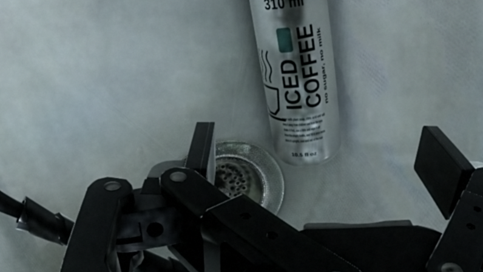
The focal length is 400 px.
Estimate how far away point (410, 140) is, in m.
0.25
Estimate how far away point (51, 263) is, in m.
0.34
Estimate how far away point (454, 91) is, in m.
0.20
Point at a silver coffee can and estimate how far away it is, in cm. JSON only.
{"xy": [292, 16], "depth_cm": 26.4}
